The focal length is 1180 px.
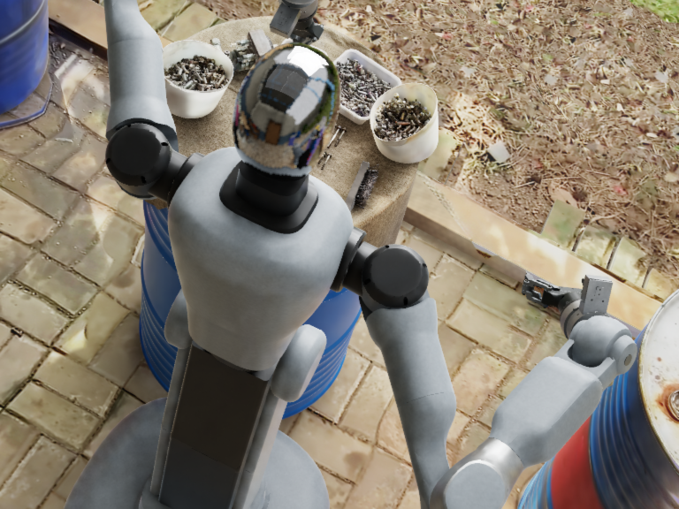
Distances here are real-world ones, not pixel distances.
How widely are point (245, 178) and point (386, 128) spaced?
808mm

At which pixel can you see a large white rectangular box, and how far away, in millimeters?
(344, 56), 2538 millimeters

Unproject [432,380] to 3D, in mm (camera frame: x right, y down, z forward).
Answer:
(136, 183, 1722)

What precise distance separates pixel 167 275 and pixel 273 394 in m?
0.612

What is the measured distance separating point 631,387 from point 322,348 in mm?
638

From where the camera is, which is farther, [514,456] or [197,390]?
[197,390]

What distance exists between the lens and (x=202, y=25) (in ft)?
12.338

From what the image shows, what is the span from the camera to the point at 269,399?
2139 mm

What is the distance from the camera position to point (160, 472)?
96.80 inches

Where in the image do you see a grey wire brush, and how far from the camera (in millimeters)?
(363, 172), 2385 millimeters

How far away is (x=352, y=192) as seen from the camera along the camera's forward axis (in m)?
2.351

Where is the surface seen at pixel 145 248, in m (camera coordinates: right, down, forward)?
(-0.454, -0.013, 2.765)

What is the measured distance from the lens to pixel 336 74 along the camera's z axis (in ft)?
5.169

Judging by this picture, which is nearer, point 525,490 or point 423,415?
point 423,415

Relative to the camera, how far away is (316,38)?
234.7 centimetres

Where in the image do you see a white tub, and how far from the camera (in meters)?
[424,144], 2.405 meters

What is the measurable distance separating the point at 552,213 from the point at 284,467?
4.317 ft

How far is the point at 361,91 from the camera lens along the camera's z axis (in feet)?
8.214

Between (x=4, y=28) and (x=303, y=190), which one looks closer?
(x=303, y=190)

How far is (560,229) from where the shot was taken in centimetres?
354.8
